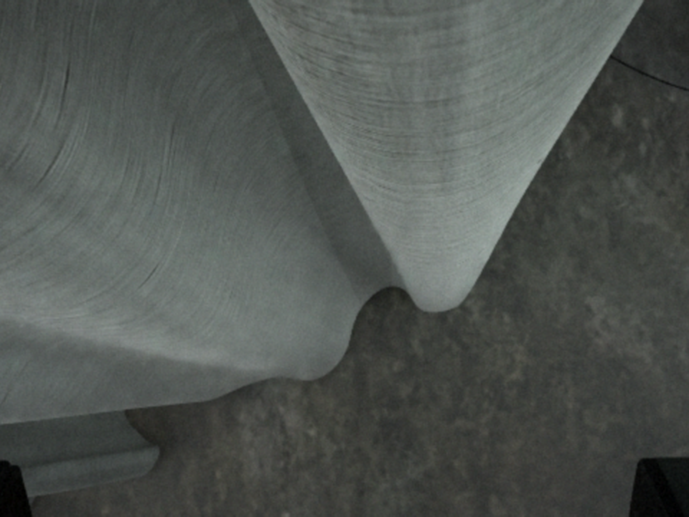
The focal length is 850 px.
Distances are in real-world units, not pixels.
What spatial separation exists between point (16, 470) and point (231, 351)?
0.622 metres

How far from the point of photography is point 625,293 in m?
1.533

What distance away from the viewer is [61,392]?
81.0cm

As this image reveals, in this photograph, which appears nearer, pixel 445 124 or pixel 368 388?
pixel 445 124

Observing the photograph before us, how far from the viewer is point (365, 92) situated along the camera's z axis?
0.139 metres

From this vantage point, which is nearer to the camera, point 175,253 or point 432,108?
point 432,108

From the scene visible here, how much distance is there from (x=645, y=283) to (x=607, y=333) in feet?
0.379

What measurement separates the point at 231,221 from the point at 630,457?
1162 millimetres

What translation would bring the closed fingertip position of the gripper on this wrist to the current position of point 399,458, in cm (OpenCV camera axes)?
(10.0, 32.8, 138.4)

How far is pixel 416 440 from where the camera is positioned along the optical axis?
1.520 meters

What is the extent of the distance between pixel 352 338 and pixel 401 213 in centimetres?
130.0

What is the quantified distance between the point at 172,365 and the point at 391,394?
56.4 cm

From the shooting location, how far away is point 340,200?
0.770 metres

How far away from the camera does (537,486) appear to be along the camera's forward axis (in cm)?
150.0

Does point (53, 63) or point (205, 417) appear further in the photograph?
point (205, 417)

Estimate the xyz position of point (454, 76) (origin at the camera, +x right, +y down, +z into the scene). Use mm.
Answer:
(17, -28, 129)

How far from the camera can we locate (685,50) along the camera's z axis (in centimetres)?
158.2

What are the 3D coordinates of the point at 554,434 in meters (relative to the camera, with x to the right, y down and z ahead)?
(0.376, 0.315, 1.509)

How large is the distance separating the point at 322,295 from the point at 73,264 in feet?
2.440

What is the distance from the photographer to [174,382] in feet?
3.826

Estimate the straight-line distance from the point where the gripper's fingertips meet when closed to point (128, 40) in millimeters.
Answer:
224

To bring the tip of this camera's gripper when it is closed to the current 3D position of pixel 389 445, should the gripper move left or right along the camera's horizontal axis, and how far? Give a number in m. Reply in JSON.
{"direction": "right", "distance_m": 0.083}

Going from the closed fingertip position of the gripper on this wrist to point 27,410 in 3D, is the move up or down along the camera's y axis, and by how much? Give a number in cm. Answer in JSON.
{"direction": "down", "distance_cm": 10.4}

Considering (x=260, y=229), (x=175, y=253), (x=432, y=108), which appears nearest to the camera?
(x=432, y=108)

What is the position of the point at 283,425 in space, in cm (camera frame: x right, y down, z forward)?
(-11.0, 30.2, 153.6)

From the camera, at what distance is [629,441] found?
150.1cm

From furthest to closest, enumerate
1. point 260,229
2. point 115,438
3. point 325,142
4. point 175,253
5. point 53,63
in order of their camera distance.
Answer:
point 115,438
point 260,229
point 325,142
point 175,253
point 53,63
